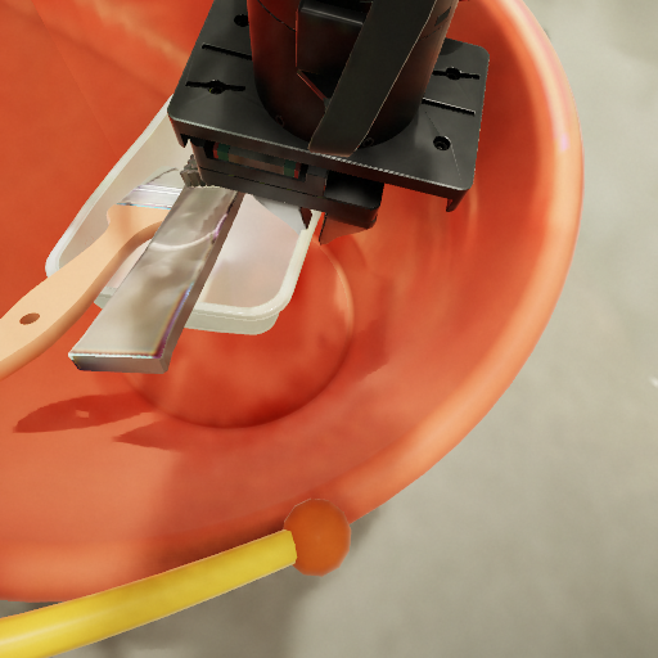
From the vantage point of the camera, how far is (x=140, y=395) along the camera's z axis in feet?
0.951

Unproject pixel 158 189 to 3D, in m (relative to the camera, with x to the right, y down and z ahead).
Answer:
(-0.098, -0.081, 0.236)

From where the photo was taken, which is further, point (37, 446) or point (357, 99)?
point (37, 446)

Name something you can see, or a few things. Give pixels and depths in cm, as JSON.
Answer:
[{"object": "wire brush", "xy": [125, 323], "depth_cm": 14.7}]

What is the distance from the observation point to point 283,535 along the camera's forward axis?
8.5 centimetres

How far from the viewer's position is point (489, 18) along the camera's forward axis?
184 millimetres

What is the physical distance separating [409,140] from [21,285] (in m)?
0.225

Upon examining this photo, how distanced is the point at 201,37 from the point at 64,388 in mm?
179

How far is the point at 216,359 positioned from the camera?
1.010 feet

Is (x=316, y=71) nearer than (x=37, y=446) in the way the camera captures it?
Yes

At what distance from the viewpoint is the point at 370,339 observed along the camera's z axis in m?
0.274

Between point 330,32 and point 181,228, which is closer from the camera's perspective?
point 330,32

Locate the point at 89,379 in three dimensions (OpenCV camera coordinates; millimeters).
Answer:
(-145, 31, 246)

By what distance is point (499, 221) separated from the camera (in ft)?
0.562

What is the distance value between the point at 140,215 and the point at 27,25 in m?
0.112

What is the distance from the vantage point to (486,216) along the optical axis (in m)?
0.183

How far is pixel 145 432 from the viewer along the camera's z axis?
0.222m

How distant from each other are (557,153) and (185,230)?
0.518 feet
